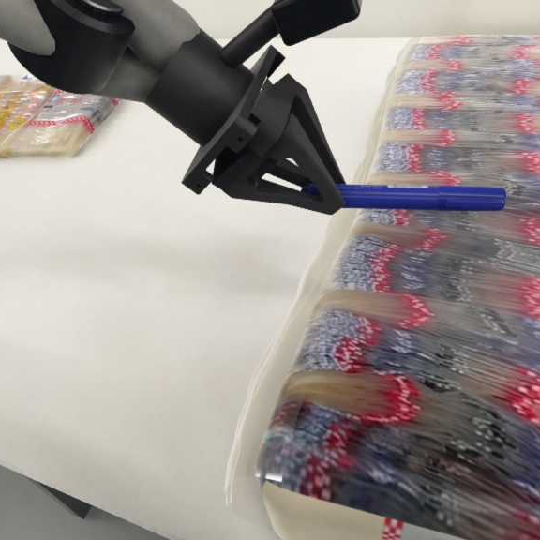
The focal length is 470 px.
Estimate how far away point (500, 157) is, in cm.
43.3
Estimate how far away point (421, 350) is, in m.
0.30
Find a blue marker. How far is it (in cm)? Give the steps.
Pixel: (382, 199)
Endpoints: (342, 196), (438, 197)
Size in the image = sqrt((438 - 342)^2 + (197 - 196)^2) = 96 px
Actual size: about 6.3 cm
Distance from the camera = focal length * actual size / size in the image = 470 * 6.3 / 96 = 30.8 cm
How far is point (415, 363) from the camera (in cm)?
29.7
